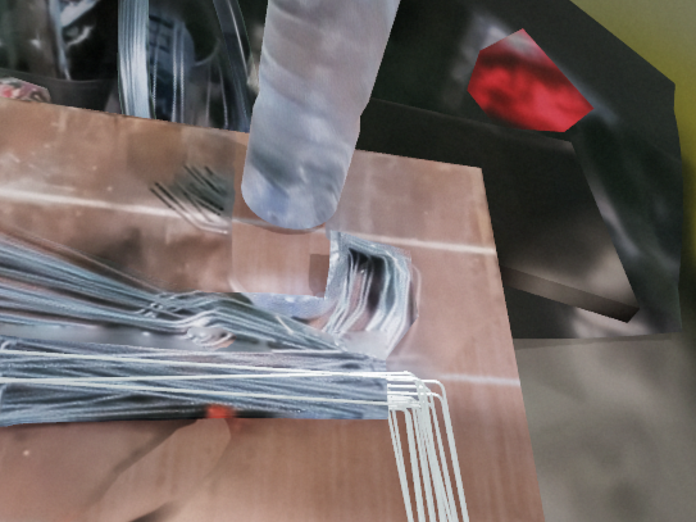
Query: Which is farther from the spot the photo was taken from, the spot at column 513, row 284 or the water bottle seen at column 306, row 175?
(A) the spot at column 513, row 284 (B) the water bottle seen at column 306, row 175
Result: A
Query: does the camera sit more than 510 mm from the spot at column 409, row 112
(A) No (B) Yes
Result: B
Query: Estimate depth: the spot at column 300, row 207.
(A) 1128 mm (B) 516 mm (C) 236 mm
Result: B
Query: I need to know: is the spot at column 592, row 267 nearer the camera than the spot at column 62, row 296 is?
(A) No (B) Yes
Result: A
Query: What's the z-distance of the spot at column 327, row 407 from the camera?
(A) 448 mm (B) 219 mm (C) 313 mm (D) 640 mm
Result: A
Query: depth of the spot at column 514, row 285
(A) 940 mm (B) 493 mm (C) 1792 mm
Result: A
